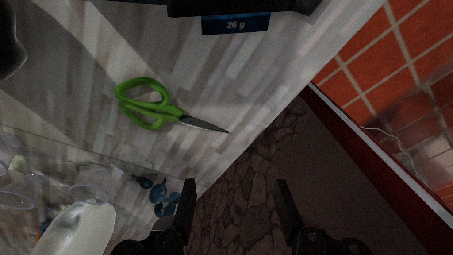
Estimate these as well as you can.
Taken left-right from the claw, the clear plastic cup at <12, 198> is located 13.3 inches left.
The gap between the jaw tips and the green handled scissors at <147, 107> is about 5.1 inches.
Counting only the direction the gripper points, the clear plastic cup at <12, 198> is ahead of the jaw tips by 3.1 inches.
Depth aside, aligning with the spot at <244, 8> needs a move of 0.2 inches right and 4.7 inches up.
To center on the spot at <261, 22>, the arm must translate right.
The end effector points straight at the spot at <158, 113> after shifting 3.4 inches left and 0.9 inches up.
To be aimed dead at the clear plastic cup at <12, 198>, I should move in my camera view down.
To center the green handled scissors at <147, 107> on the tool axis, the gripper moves 3.8 inches left and 1.2 inches up.
